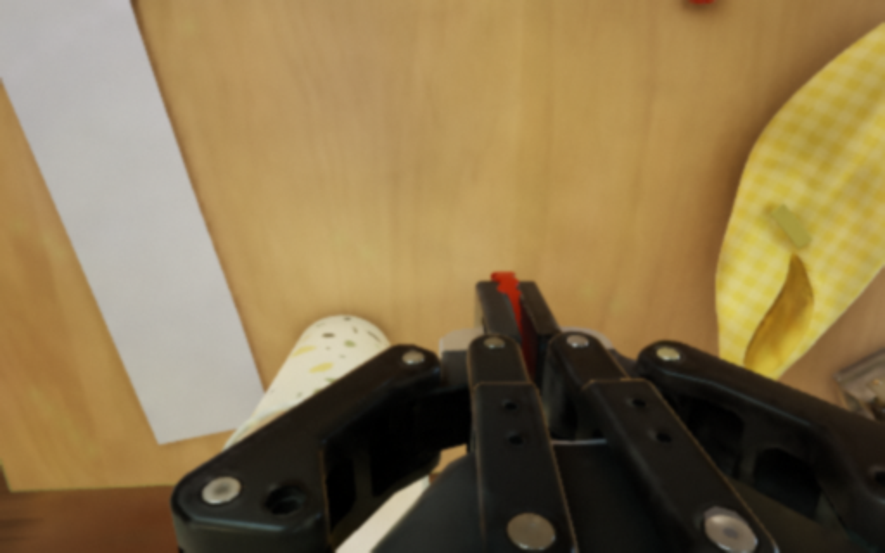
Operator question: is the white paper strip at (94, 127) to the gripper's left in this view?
yes

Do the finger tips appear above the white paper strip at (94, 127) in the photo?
no

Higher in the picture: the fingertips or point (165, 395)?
the fingertips

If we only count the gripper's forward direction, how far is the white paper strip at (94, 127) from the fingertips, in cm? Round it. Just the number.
14

